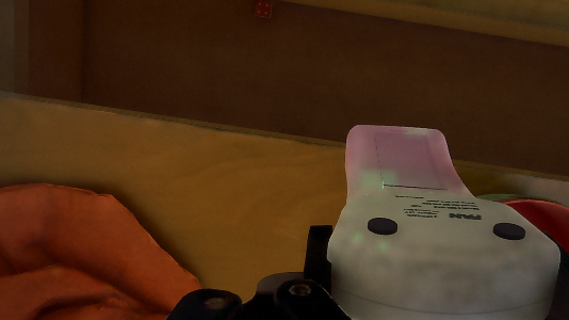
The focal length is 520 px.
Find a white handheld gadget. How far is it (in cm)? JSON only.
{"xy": [417, 273], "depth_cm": 12.8}
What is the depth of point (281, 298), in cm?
11.5
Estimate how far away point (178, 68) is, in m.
0.54
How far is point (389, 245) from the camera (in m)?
0.13
